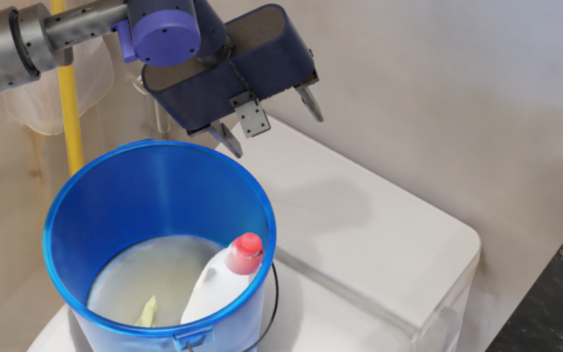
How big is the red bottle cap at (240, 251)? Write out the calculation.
Real size ≈ 4.0 cm
Edge pixels: (230, 244), (260, 264)
Apparent size = sqrt((260 - 230)^2 + (264 - 244)^2) = 36 px
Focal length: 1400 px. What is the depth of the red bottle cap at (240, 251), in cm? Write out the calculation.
Depth = focal length * real size / apparent size = 1400 * 4.0 / 36 = 155.6 cm
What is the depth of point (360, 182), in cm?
192.1
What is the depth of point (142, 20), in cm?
122.0
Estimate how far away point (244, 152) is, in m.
1.954
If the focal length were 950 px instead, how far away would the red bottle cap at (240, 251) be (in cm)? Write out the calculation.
Depth = focal length * real size / apparent size = 950 * 4.0 / 36 = 105.6 cm
